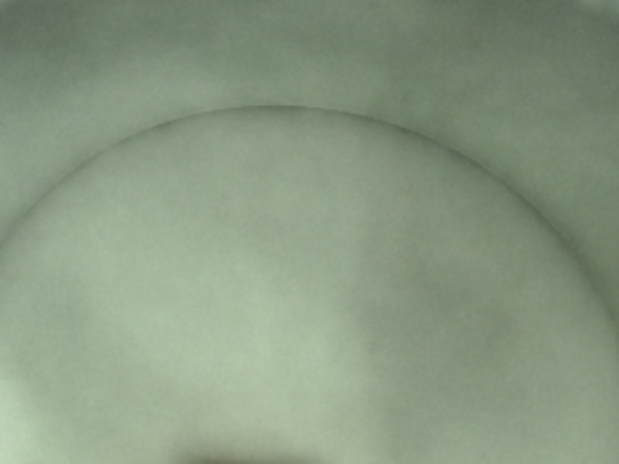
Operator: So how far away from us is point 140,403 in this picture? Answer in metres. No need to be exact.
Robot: about 0.19 m
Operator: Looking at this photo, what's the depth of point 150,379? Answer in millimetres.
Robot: about 192 mm
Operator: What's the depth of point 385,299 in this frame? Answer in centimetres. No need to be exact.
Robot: about 19 cm
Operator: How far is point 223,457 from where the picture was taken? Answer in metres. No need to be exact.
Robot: about 0.19 m
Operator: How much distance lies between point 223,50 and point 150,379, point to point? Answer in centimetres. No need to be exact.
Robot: about 5 cm
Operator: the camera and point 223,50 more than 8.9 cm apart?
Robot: yes
